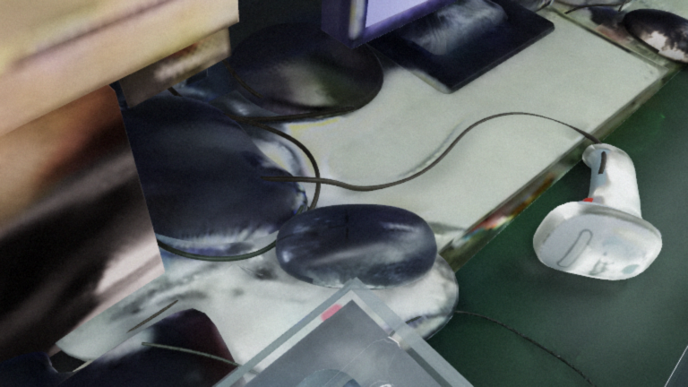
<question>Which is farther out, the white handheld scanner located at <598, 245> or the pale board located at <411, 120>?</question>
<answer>the pale board</answer>
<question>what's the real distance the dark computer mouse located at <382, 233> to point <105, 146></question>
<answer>approx. 18.1 centimeters</answer>
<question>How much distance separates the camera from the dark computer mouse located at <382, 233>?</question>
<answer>approx. 35.7 centimeters</answer>
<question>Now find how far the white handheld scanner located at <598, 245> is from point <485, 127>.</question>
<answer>approx. 16.7 centimeters</answer>
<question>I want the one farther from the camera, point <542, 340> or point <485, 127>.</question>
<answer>point <485, 127></answer>
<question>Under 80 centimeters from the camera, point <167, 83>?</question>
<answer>yes</answer>
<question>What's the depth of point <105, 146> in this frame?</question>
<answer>approx. 26.0 centimeters</answer>
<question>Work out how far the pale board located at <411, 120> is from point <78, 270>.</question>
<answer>approx. 31.6 centimeters</answer>
